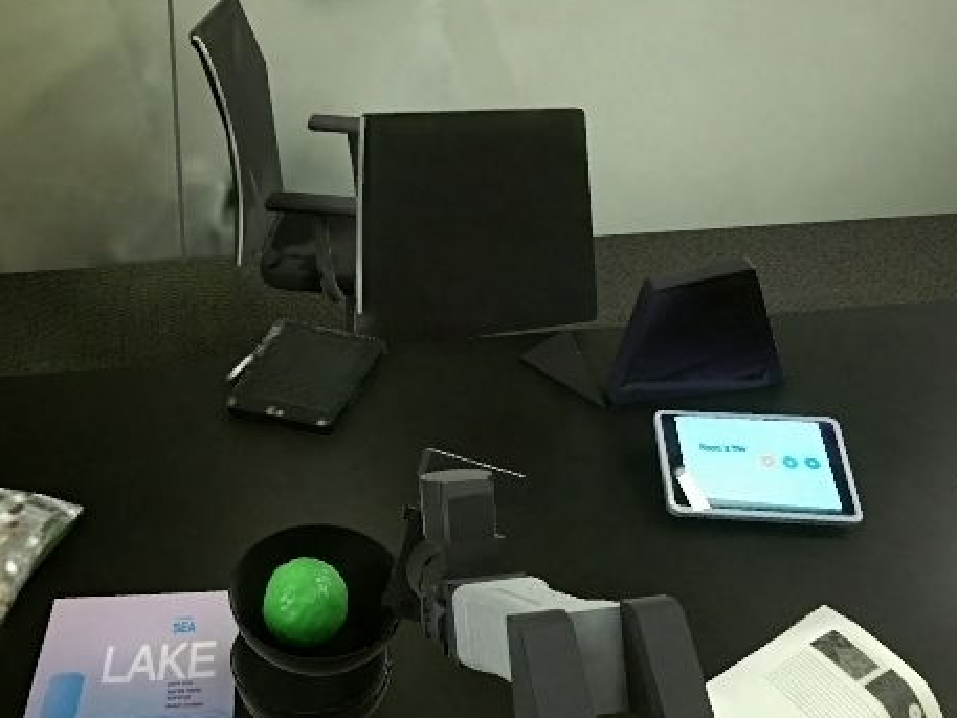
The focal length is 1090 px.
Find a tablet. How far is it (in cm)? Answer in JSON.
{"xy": [723, 455], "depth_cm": 153.6}
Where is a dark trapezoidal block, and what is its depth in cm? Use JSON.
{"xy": [706, 344], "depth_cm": 171.5}
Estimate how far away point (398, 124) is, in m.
1.967
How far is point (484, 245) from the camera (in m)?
2.072
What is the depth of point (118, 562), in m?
1.368
